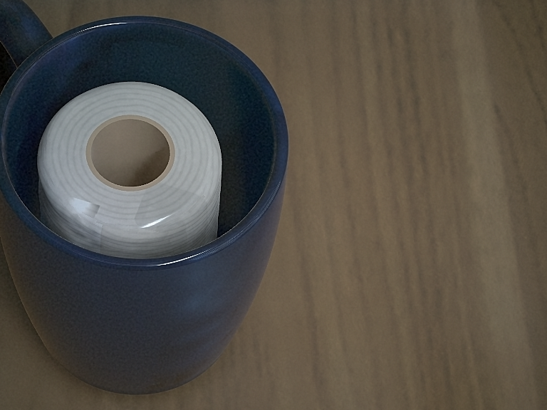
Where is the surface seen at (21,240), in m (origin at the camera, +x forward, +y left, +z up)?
(0.491, 0.068, -0.010)

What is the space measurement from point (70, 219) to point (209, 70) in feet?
0.22

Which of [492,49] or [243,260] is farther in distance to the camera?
[492,49]

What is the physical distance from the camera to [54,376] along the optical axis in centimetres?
57.4

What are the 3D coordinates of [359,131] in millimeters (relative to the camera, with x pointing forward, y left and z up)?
(628, -30, 26)

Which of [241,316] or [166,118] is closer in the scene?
[166,118]

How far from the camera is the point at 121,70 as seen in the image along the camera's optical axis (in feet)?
1.76

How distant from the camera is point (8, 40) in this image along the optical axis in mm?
528

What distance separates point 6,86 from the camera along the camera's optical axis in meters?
0.50

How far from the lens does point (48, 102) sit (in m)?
0.53

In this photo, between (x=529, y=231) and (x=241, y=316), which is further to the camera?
(x=529, y=231)

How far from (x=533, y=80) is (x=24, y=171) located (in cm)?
20.0

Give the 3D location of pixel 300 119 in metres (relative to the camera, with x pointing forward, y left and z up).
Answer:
(0.629, -0.009, 0.030)

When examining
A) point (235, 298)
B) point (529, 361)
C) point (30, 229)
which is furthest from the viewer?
point (529, 361)

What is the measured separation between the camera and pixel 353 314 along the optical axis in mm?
593

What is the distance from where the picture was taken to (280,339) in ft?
1.92

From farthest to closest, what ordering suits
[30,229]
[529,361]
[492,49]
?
1. [492,49]
2. [529,361]
3. [30,229]

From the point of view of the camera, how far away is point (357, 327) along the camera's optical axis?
1.938ft

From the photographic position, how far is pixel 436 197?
617mm

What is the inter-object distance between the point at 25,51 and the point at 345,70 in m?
0.15

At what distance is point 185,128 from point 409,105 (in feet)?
0.49

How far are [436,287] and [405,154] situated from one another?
52 mm

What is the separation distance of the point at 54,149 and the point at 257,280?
0.239ft
